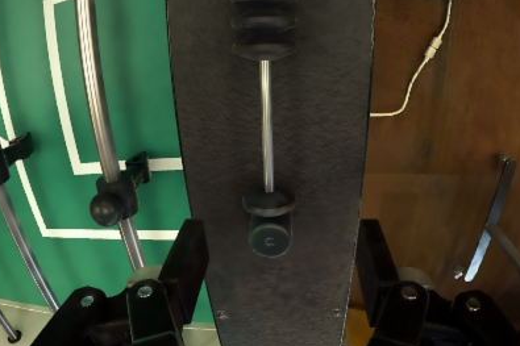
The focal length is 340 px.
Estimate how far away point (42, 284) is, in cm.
31.2
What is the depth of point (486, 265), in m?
1.416
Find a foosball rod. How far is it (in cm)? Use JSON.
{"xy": [124, 203], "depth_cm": 25.1}
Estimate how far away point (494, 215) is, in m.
1.142
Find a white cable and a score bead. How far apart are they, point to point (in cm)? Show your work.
White cable: at (437, 44), depth ≈ 91.0 cm
Score bead: at (285, 204), depth ≈ 18.9 cm
Offset across the image ≈ 66.8 cm
Depth offset = 91.0 - 18.9 = 72.1 cm
Total distance = √(offset across the image² + depth offset²) = √(66.8² + 72.1²) = 98.3 cm
